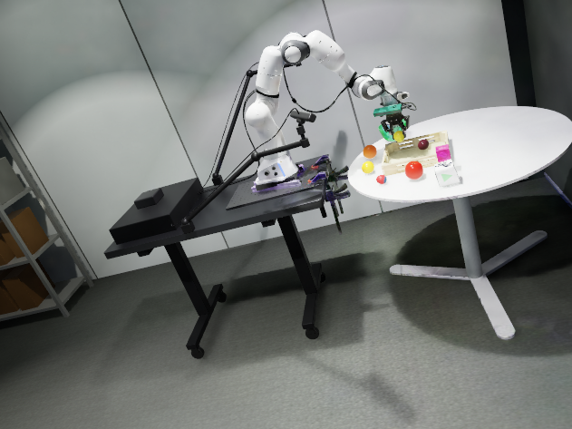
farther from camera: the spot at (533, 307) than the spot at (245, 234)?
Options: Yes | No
No
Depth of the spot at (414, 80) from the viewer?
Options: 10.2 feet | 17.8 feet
10.2 feet
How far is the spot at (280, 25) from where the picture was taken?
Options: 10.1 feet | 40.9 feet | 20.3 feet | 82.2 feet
10.1 feet
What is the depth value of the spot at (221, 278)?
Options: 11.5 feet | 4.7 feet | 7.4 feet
11.5 feet
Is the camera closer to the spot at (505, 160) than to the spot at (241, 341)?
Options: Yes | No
Yes
